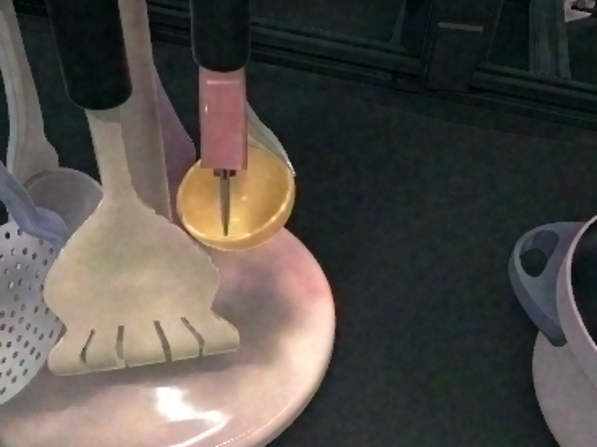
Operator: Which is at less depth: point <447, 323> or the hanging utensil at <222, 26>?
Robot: the hanging utensil at <222, 26>
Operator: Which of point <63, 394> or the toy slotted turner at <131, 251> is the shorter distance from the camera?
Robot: the toy slotted turner at <131, 251>
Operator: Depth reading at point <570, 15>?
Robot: 0.491 m
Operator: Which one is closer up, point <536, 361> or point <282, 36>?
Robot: point <536, 361>
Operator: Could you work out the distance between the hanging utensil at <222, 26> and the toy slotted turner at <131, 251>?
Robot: 0.060 m
